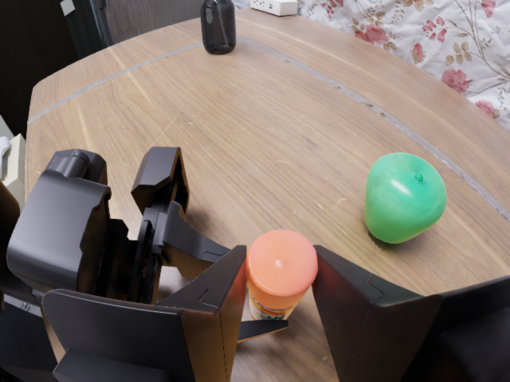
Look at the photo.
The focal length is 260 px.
The green toy apple: still ahead of the fingertips after they advance 100 millimeters in the direction they face? (Y/N)
N
Is the dark spray bottle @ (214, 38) right of the gripper or left of it? Answer in a sentence.
For the dark spray bottle, it's left.
sideways move needed to align with the green toy apple, in mm? Tell me briefly.
Just about 88 millimeters to the right.
Along the gripper's pointing direction, how far is the fingertip plane from the dark spray bottle, in mm? Tell me briefly.
366 millimeters along the approach axis.
Up or down relative to the camera picture to get the arm pointing at the dark spray bottle? Tell me briefly.
Up, in the image.
